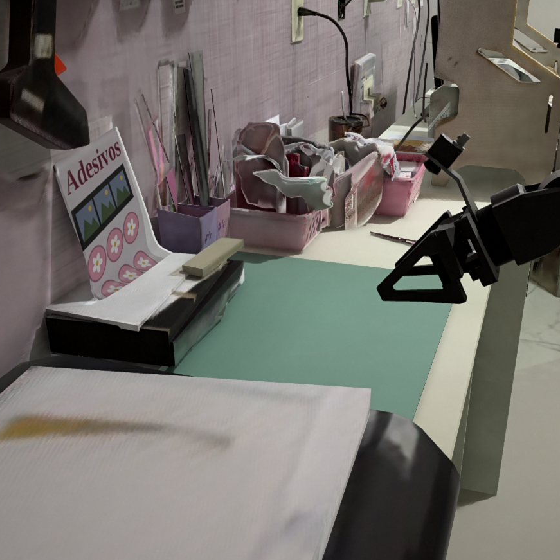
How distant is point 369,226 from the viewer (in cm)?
135.7

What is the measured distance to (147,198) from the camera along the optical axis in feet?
3.597

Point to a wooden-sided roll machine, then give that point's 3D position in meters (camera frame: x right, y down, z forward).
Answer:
[494,118], at (0.436, -0.327, 1.495)

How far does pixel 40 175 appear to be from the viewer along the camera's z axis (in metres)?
0.856

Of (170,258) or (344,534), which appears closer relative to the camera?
(344,534)

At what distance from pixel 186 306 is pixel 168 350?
0.237 ft

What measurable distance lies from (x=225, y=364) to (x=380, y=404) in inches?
7.89

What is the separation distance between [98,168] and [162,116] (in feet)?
0.646

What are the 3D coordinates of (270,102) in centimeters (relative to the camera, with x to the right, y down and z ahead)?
(-1.8, -36.3, 152.0)

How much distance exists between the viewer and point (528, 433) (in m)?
2.023

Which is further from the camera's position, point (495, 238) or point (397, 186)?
point (397, 186)

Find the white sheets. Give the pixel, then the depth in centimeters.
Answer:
(149, 292), 93.5 centimeters

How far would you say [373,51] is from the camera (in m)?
2.337

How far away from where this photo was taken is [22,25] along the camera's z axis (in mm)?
748

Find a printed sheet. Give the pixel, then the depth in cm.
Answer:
[102, 177], 95.4 cm

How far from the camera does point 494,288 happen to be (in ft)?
5.210

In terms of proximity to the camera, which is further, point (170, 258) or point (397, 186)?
point (397, 186)

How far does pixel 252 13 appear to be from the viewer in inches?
54.03

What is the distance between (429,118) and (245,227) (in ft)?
1.792

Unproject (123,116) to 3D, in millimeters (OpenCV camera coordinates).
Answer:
(-211, -221, 1007)
